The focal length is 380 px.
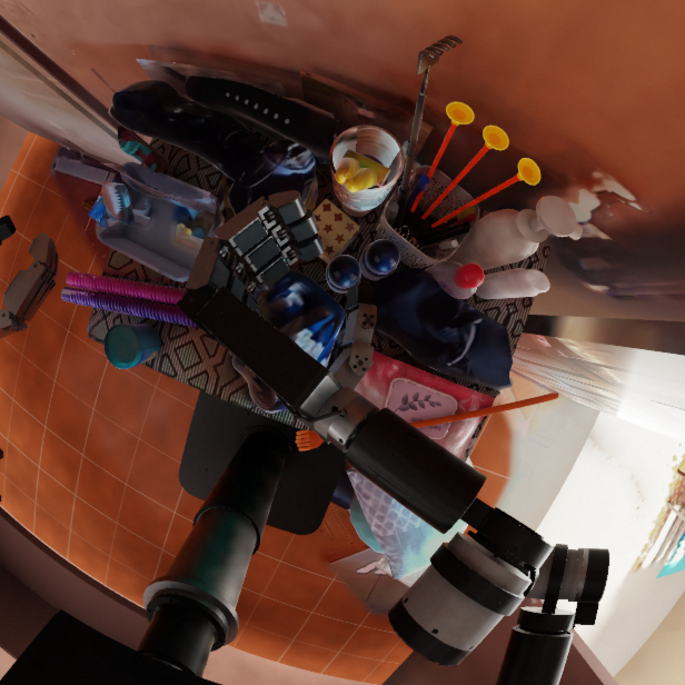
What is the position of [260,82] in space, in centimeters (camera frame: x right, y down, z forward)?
(-9.6, -28.6, 34.3)

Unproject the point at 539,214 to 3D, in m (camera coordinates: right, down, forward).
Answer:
(0.159, -0.103, 0.263)

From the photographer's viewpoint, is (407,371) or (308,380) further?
(407,371)

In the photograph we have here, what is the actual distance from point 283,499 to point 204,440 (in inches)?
13.96

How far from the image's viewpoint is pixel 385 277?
0.46m

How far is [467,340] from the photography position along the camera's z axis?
443 mm

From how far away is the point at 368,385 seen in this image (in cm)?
48.3

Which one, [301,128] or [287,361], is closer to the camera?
[287,361]

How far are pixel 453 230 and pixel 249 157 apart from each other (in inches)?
9.92

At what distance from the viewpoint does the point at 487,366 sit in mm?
457

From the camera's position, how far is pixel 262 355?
257 mm

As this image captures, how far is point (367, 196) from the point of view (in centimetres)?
36.1

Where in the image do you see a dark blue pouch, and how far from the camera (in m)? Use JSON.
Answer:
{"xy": [417, 323], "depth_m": 0.441}

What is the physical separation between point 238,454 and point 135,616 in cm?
125.8

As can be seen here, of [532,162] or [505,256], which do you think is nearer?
[532,162]

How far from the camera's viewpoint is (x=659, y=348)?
0.968ft

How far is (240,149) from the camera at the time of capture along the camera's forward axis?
38.4cm

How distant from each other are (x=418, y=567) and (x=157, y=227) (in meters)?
1.16

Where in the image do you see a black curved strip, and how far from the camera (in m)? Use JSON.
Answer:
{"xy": [218, 96], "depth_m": 0.349}
